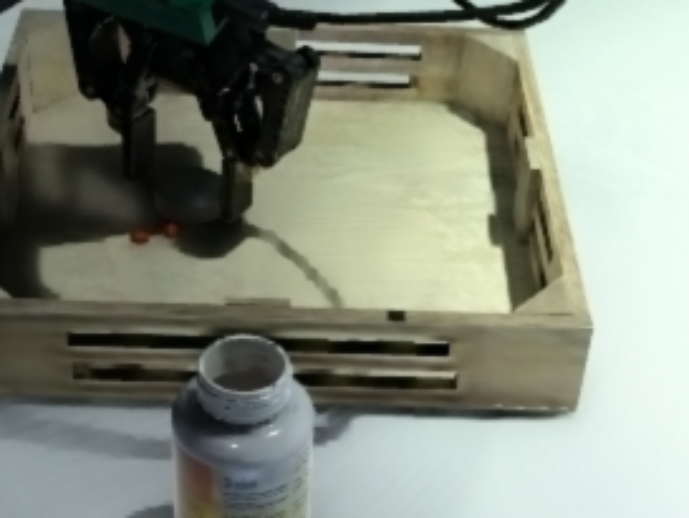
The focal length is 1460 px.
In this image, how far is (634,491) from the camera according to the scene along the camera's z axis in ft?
2.121

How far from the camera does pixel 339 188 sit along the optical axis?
2.691ft

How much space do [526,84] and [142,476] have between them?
330 mm

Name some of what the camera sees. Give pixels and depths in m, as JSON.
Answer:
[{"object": "bottle", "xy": [241, 397], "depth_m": 0.543}]

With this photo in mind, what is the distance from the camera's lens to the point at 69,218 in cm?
78.4

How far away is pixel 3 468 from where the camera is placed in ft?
2.090

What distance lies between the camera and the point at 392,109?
2.922 feet

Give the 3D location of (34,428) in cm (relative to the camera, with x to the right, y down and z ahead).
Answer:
(-14.1, 7.7, 65.8)

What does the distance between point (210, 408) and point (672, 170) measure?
1.329ft

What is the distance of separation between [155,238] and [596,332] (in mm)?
235

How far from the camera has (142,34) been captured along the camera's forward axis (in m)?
0.732

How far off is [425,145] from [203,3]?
0.285 meters

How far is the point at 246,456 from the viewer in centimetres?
54.8

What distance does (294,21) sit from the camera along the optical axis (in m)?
0.600

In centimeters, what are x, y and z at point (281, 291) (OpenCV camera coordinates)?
(-3.2, 1.7, 74.3)
